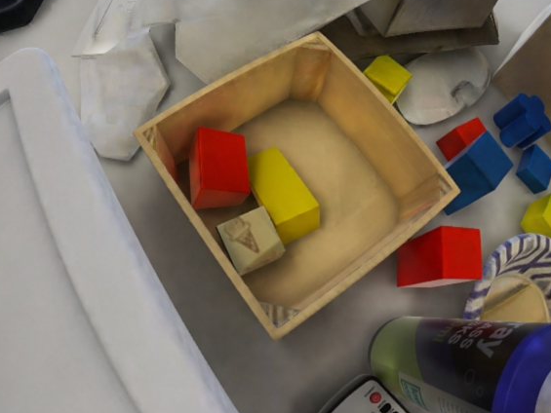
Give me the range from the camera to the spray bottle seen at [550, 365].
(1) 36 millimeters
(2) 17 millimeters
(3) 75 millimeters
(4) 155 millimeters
(3) 75 millimeters
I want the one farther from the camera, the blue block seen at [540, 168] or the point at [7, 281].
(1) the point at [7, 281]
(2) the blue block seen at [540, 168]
(2) the blue block seen at [540, 168]
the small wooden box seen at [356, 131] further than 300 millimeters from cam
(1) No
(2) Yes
(1) No
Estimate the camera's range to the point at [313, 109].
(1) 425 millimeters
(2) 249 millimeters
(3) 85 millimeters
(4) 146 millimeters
(2) 249 millimeters
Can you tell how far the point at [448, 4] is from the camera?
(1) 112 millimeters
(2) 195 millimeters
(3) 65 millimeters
(2) 195 millimeters
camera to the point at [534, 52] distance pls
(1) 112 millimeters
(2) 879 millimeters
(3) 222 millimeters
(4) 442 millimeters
(3) 222 millimeters
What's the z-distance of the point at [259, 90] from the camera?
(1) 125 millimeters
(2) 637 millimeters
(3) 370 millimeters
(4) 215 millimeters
(4) 215 millimeters
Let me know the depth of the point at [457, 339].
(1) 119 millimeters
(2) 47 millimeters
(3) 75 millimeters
(1) 119 millimeters
